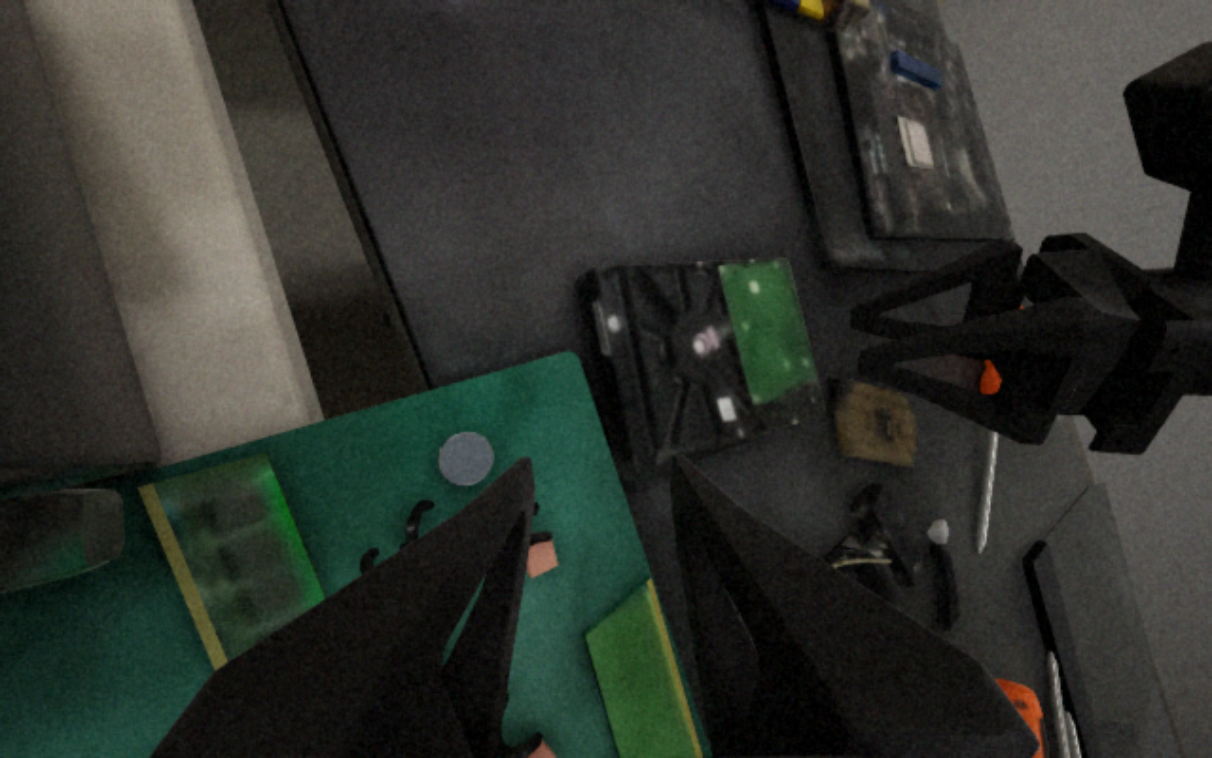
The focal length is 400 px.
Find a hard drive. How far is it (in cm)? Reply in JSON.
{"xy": [654, 342], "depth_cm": 19.5}
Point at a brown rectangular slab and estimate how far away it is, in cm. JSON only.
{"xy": [887, 415], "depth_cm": 30.6}
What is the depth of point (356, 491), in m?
0.14
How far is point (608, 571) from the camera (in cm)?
17.7
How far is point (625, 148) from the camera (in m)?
0.23
